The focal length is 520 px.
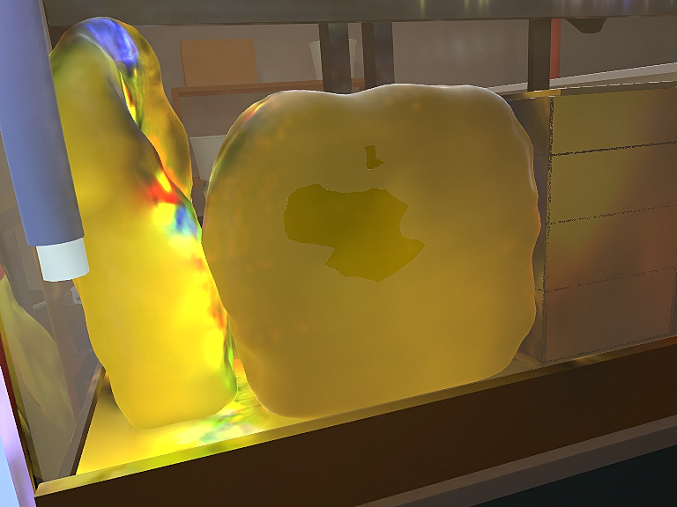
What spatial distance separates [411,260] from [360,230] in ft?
0.133

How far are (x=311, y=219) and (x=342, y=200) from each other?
2.1 cm

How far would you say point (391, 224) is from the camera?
0.305m

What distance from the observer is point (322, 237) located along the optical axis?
295mm

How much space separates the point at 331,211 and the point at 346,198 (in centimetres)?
1.2

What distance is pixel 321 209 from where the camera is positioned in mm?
291

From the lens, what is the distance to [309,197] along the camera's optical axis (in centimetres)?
28.8

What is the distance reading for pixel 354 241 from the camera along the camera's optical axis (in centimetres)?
30.1

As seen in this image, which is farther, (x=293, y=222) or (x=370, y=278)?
(x=370, y=278)

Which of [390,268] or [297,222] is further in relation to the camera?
[390,268]

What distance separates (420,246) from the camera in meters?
0.315

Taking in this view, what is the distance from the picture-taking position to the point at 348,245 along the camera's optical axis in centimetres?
30.1

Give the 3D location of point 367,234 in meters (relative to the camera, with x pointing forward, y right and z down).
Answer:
(0.301, 0.017, -0.011)

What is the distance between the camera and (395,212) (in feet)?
0.997

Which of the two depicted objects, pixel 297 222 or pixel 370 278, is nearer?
pixel 297 222

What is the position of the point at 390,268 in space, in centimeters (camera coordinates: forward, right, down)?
(31.2, 3.2, 0.9)

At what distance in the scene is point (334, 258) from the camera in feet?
0.987

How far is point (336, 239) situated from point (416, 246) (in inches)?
2.01

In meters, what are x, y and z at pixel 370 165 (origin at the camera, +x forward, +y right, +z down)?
(0.295, 0.018, -0.050)

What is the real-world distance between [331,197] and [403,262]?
0.200ft

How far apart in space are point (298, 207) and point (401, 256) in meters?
0.070
